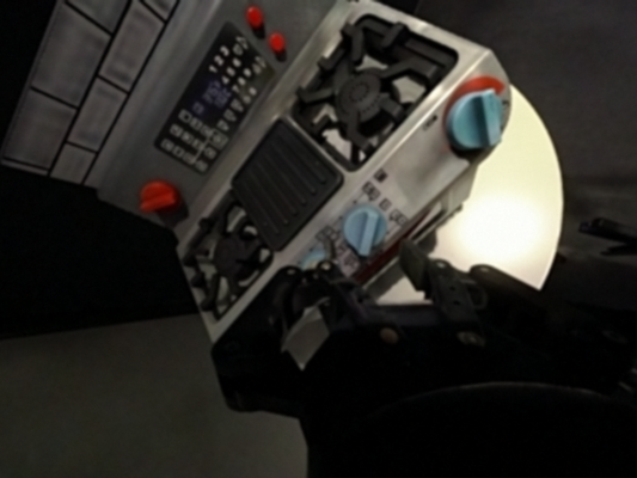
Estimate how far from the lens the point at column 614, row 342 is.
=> 6.9cm or so.
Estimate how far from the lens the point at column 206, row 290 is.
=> 29.1cm or so.
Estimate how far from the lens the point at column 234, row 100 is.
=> 26.6cm or so.
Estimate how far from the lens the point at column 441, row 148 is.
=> 18.5cm or so.
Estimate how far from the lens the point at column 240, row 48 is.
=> 24.1cm or so.
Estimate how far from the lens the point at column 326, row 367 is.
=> 6.9cm or so.
